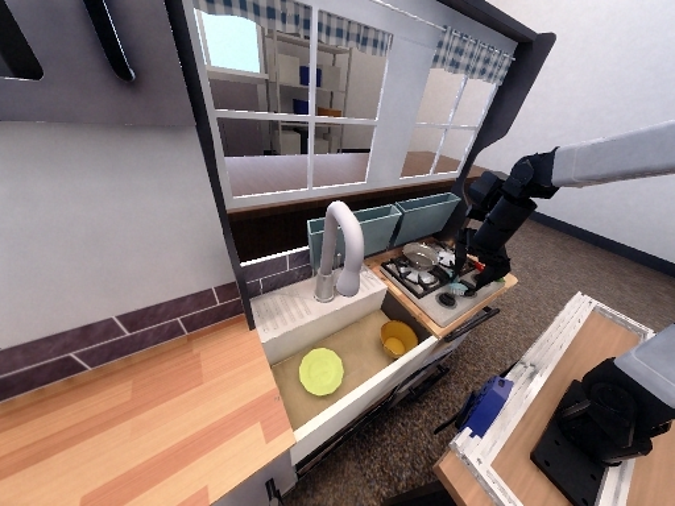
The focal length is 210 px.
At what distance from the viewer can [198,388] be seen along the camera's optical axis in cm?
32.4

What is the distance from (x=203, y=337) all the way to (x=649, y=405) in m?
0.615

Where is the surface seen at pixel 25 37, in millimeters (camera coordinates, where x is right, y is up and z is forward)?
(-201, 139, 136)

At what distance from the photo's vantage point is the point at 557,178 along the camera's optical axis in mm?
308

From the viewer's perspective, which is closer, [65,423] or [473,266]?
[65,423]

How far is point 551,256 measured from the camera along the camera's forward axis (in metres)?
1.793

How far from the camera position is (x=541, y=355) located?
40.9 cm

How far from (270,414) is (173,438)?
0.403 feet

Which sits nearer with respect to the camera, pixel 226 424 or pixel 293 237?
pixel 226 424

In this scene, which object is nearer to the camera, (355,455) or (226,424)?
(226,424)

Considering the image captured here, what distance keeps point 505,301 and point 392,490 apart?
3.883 feet

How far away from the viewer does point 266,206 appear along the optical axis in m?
0.511

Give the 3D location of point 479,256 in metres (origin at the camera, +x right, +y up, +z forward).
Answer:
(0.292, -0.007, 0.433)

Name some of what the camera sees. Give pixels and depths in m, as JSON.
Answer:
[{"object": "faucet", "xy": [346, 278], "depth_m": 0.305}, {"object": "oven door", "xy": [415, 395], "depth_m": 0.702}, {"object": "silver metal pot", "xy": [418, 256], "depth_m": 0.611}, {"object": "orange bowl", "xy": [394, 344], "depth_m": 0.512}, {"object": "yellow green plate", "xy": [314, 369], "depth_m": 0.450}]

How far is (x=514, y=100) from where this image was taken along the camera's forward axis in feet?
1.623

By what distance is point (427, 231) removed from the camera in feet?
2.183

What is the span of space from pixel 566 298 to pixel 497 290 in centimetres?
135.3

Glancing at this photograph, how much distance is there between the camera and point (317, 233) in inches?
16.11
